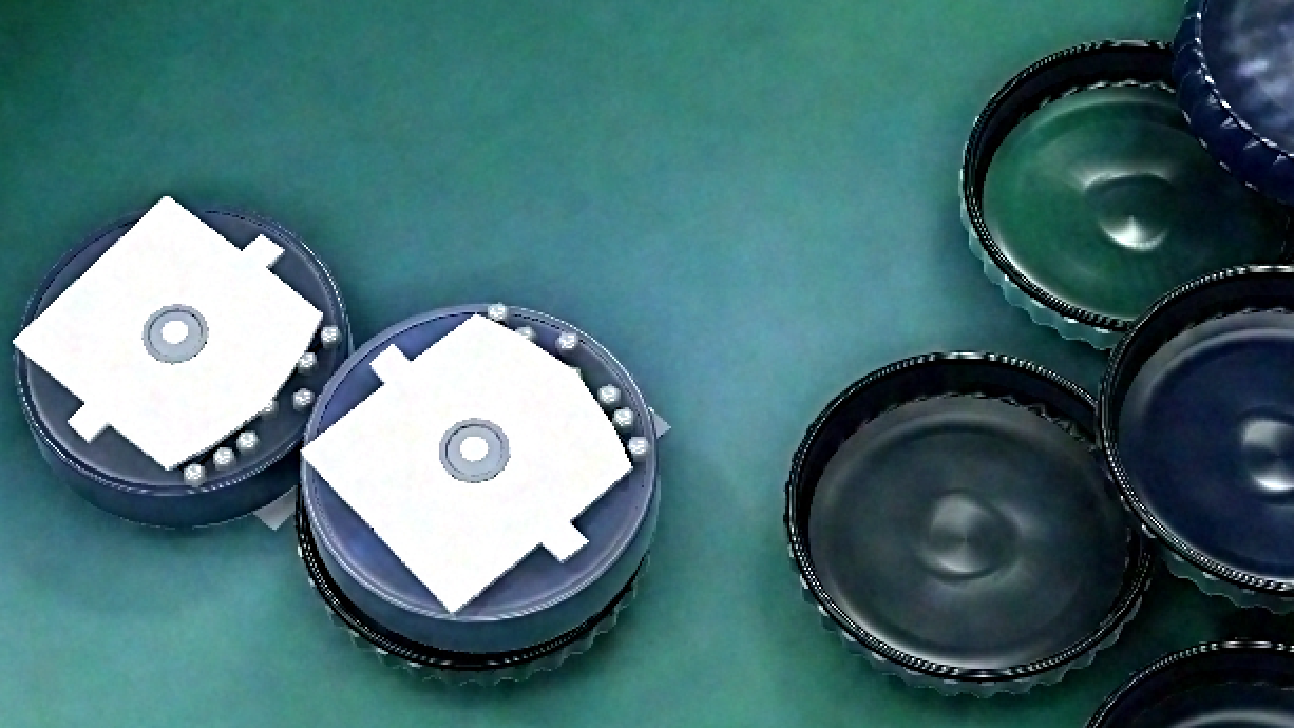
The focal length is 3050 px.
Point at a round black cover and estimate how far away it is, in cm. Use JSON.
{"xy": [915, 577], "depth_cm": 46.4}
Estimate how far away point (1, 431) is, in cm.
49.5
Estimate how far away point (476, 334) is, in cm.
46.4
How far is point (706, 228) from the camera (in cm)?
50.0
